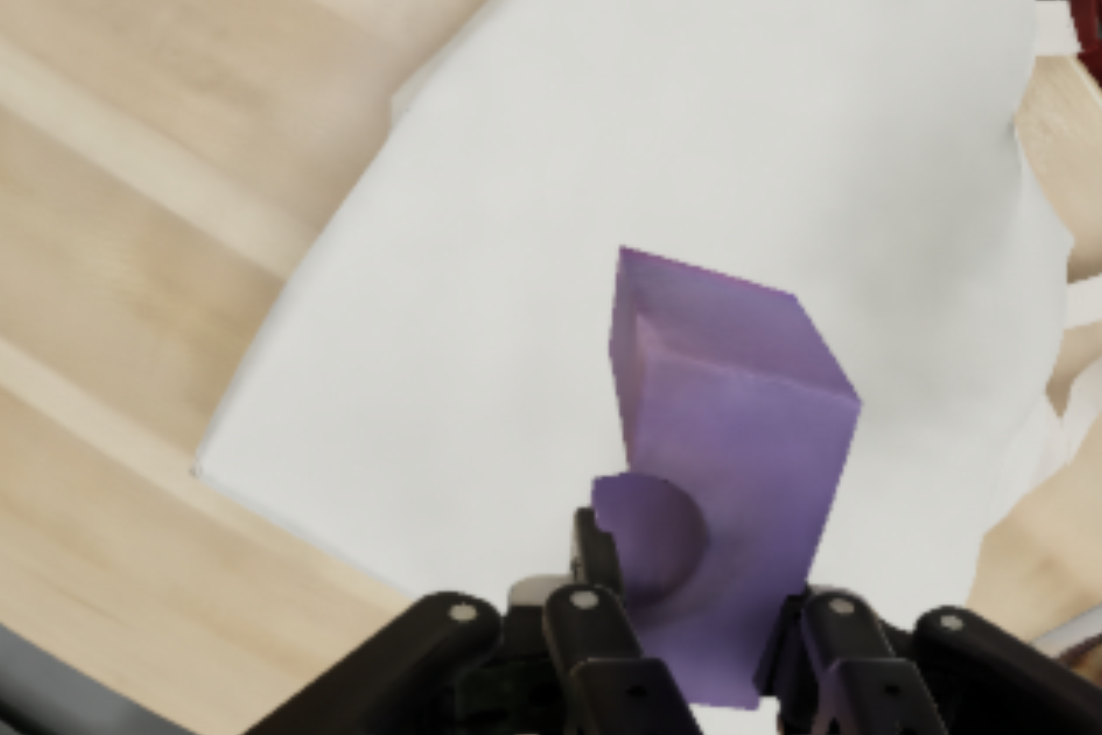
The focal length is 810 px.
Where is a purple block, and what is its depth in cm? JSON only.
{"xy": [722, 397], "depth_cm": 11.1}
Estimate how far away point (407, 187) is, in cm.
25.5
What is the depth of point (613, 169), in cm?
25.8
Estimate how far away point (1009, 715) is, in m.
0.110
